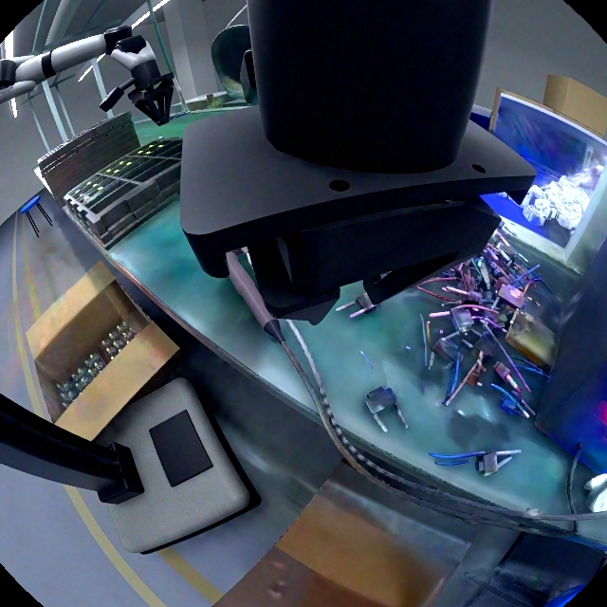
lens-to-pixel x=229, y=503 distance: 22 in
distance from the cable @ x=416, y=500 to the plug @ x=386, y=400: 3 in
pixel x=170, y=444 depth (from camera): 26 in
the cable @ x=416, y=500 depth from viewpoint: 6 in
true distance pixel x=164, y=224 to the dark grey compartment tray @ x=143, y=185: 4 in
